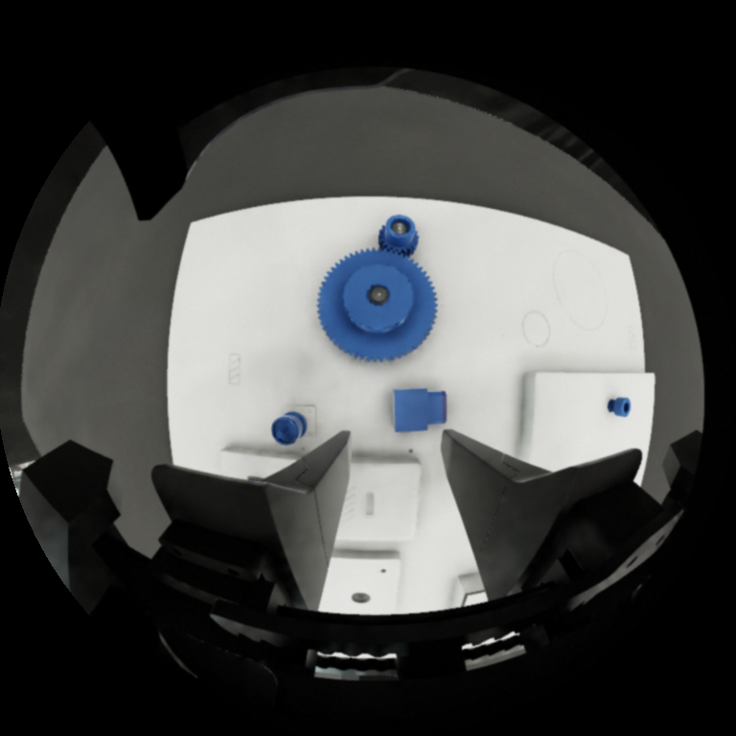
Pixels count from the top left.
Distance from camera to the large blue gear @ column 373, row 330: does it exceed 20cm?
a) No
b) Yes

a

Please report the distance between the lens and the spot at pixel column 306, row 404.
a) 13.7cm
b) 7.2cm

a

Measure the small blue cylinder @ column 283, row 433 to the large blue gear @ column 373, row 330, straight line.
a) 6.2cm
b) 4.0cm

a

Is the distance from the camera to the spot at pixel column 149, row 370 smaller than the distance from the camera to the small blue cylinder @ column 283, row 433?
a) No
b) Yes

a

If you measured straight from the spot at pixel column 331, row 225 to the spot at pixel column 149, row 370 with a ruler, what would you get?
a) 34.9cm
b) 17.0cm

b

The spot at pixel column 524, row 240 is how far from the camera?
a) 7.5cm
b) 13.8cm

b

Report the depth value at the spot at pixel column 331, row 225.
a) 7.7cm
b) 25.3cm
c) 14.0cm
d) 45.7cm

c

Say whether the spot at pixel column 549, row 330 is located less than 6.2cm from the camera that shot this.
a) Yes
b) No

b

